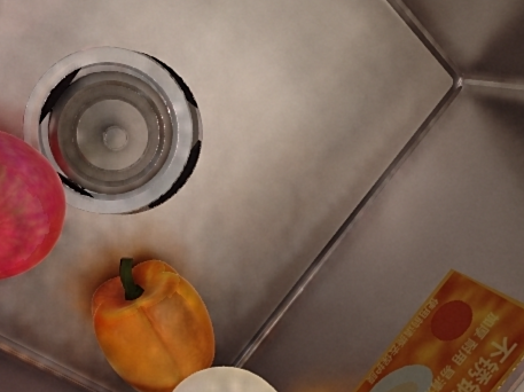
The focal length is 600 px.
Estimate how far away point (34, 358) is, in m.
0.429
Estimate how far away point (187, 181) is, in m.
0.423
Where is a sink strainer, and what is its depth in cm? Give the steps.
Position in the image: (112, 136)
Edge pixels: (66, 175), (153, 88)
Apparent size = √((153 - 66)² + (175 - 88)²) = 123 px
True size ≈ 8.2 cm
Distance from the camera = focal length · true size / apparent size = 600 · 8.2 / 123 = 40.0 cm
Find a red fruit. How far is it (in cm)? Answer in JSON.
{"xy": [8, 191], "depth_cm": 31.8}
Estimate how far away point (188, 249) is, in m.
0.441
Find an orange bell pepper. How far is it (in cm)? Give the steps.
Position in the image: (174, 326)
Edge pixels: (104, 354), (197, 291)
Apparent size = √((197 - 104)² + (354 - 291)²) = 112 px
True size ≈ 7.2 cm
Distance from the camera = focal length · true size / apparent size = 600 · 7.2 / 112 = 38.6 cm
